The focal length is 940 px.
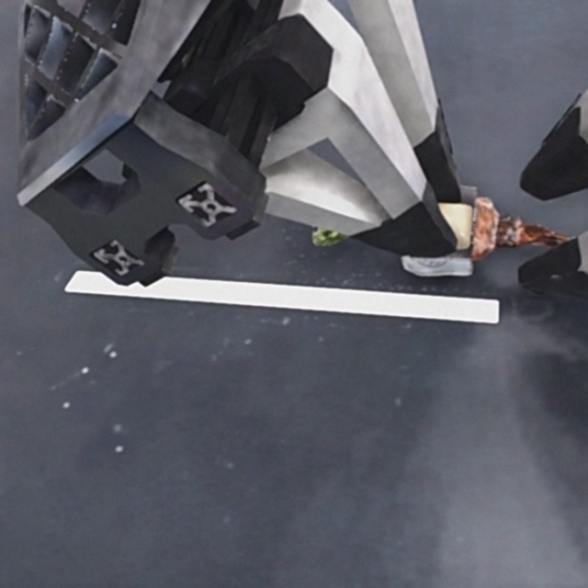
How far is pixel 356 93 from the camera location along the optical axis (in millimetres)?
210

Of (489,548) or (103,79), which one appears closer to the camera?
(103,79)

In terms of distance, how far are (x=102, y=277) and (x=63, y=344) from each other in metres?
0.030

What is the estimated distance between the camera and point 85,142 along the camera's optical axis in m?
0.177

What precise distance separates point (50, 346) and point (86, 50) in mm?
136

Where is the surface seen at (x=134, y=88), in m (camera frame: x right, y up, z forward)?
(-0.029, 0.038, 0.171)

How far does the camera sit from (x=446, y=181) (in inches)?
10.91

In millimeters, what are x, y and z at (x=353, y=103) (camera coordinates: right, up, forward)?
(13, 42, 208)

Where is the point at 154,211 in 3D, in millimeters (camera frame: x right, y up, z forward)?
(-28, 17, 189)

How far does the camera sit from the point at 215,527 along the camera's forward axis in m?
0.253

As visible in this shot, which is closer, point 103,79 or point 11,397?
point 103,79

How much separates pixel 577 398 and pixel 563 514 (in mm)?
36

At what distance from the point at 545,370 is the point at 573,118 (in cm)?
7.1

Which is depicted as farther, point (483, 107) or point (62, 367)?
point (483, 107)

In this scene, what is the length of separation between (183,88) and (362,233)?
2.87 inches

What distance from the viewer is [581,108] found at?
0.247 meters

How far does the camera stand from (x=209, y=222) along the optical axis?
18.9cm

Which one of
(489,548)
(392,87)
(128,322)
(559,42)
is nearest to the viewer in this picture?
(489,548)

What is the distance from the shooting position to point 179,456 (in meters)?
0.271

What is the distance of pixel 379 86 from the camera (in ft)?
0.745

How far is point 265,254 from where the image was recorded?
12.55 inches

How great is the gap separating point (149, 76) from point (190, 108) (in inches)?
1.45

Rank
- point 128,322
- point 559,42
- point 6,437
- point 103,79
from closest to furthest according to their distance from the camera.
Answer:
point 103,79, point 6,437, point 128,322, point 559,42
